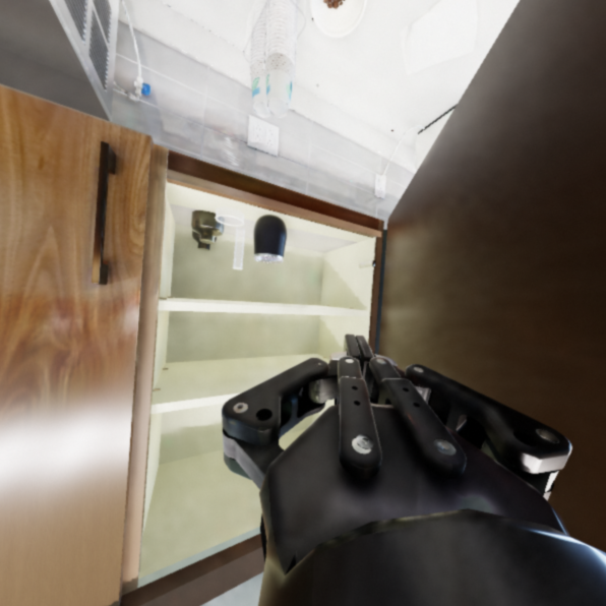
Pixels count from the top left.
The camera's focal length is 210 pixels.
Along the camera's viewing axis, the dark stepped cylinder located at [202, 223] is 22 inches out.
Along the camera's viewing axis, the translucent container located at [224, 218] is 23 inches out.
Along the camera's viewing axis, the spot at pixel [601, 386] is 4 inches out.
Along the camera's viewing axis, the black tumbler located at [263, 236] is 21 inches out.
